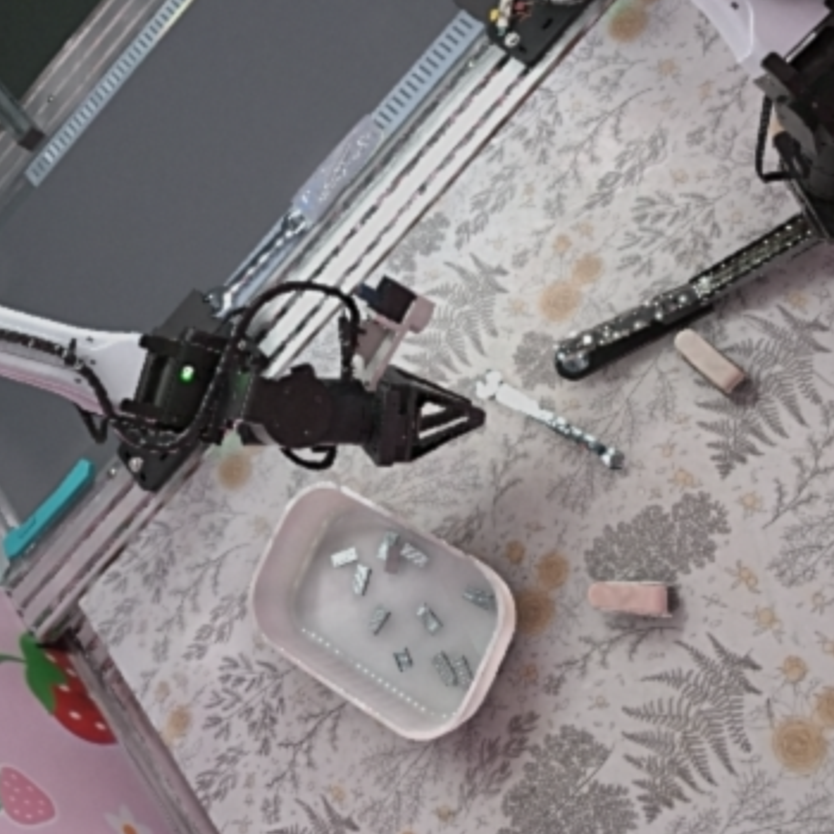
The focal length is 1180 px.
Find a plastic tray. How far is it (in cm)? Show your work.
Position in the image: (306, 584)
Edges: (336, 691), (424, 531)
Span in the image = √((424 - 336)² + (691 - 531)²) = 183 px
Actual span ≈ 17.0 cm
Depth = focal length · actual span / span in the image = 1180 · 17.0 / 183 = 109.6 cm
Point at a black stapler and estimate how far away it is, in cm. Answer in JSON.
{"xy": [689, 308], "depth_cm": 104.8}
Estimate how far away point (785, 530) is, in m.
0.98
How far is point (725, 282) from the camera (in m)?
1.03
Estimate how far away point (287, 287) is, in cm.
95.3
